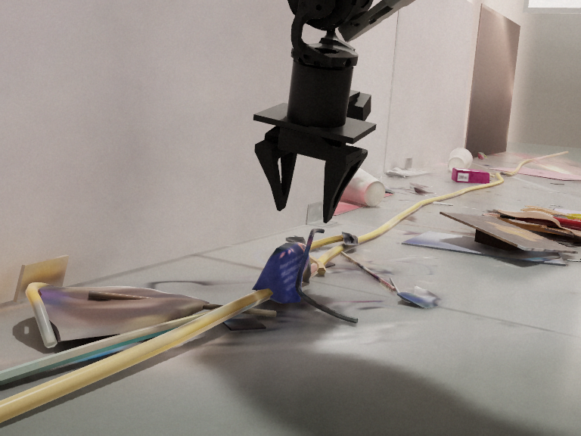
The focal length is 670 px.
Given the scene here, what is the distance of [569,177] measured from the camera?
2.13 meters

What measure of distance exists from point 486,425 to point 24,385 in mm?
322

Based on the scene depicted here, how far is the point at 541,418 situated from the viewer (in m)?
0.47

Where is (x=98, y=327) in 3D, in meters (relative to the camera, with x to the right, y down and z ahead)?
(-0.157, 0.090, 0.546)

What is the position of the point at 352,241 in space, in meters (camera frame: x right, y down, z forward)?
(0.087, 0.032, 0.927)

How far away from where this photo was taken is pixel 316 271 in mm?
799

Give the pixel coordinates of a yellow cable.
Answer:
(126, 358)

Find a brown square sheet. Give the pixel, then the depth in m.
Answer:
(524, 238), 0.979 m

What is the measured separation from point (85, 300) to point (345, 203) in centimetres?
79.2

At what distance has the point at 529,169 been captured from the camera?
7.545ft

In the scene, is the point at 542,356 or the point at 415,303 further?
the point at 415,303

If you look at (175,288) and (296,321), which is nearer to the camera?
(296,321)

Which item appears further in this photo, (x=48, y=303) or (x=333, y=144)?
(x=333, y=144)

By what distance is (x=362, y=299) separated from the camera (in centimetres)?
71.8

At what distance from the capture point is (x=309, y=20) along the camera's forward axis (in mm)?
582

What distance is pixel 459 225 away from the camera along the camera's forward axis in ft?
3.88

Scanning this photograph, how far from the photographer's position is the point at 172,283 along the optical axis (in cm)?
72.8

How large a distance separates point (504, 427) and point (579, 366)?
0.510ft

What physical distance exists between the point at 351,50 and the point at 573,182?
160.1cm
